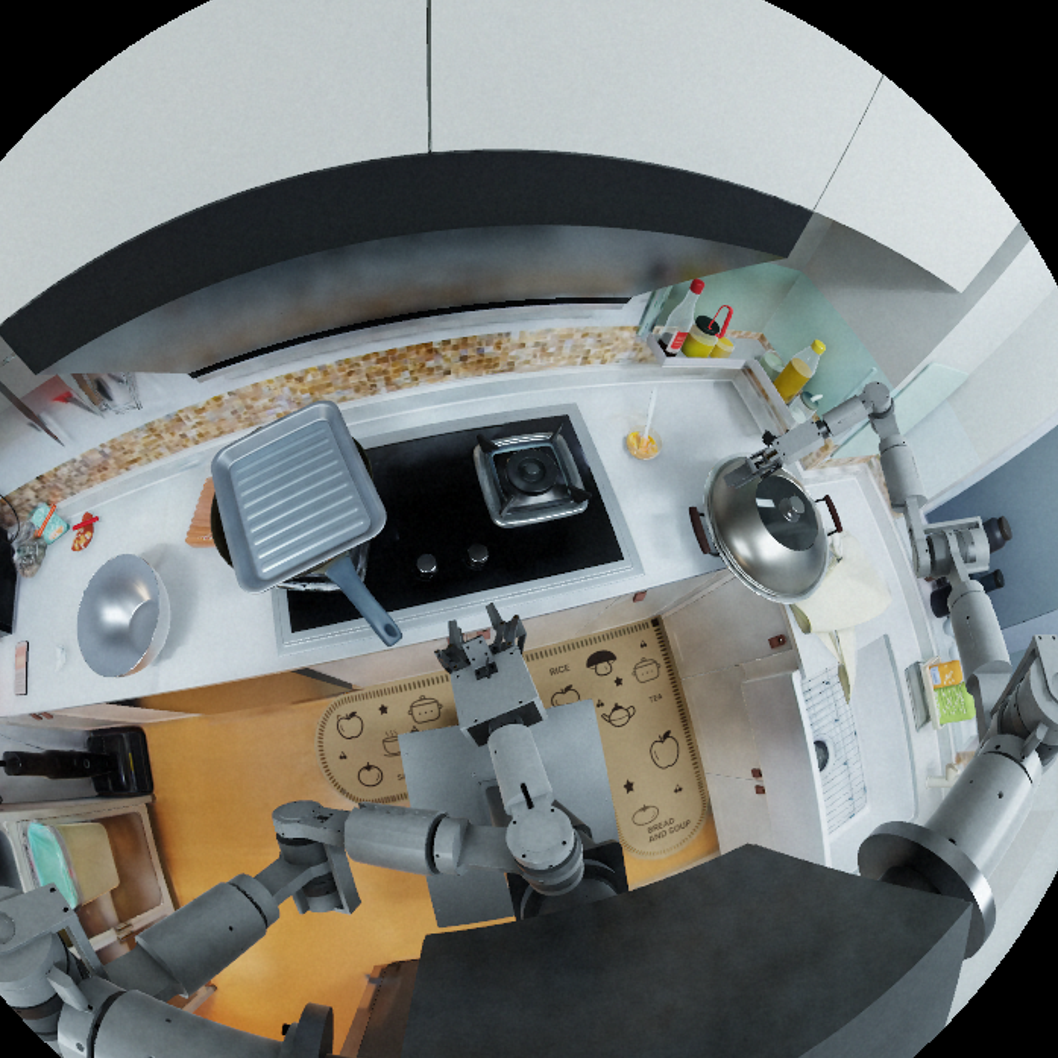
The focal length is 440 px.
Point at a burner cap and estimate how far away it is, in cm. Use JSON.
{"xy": [539, 471], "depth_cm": 99.3}
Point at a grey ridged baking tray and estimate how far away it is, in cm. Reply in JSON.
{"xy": [325, 491], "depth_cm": 77.9}
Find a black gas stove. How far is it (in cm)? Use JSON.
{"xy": [428, 480], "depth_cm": 98.6}
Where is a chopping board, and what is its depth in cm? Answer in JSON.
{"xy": [922, 399], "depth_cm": 66.8}
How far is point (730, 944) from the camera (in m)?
0.182
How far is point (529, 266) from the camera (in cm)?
48.1
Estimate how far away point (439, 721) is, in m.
1.582
